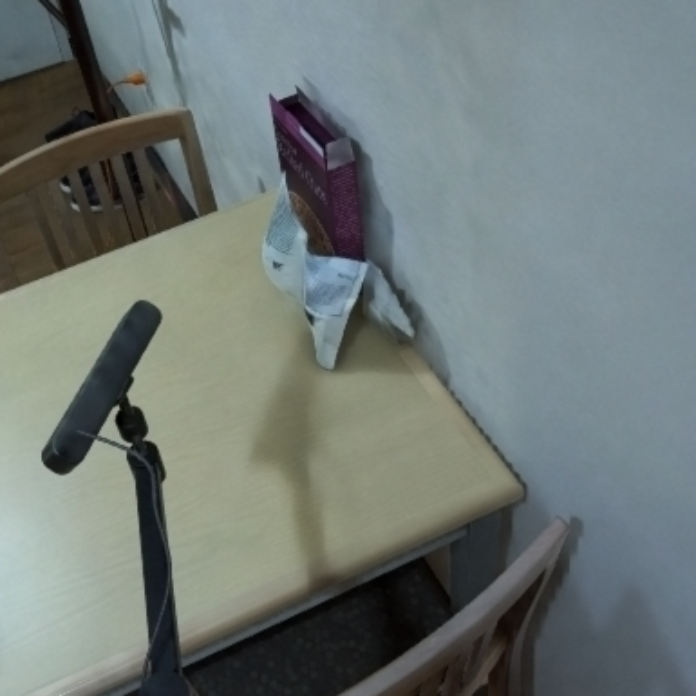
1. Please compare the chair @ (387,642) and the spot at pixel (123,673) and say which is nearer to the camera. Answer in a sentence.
Of the chair @ (387,642) and the spot at pixel (123,673), the one in front from the camera's view is the spot at pixel (123,673).
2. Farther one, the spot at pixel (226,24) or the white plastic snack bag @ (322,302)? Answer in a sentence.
Measured from the camera, the farther of the spot at pixel (226,24) and the white plastic snack bag @ (322,302) is the spot at pixel (226,24).
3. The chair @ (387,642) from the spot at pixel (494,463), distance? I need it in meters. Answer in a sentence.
The chair @ (387,642) and the spot at pixel (494,463) sit about 0.36 m from each other.
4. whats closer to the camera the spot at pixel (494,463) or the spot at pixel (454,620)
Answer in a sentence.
Measured from the camera, the closer of the spot at pixel (494,463) and the spot at pixel (454,620) is the spot at pixel (454,620).
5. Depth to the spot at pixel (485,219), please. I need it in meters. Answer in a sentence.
The depth of the spot at pixel (485,219) is 1.16 m.
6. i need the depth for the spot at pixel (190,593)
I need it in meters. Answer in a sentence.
Measured from the camera, the spot at pixel (190,593) is 1.27 m away.
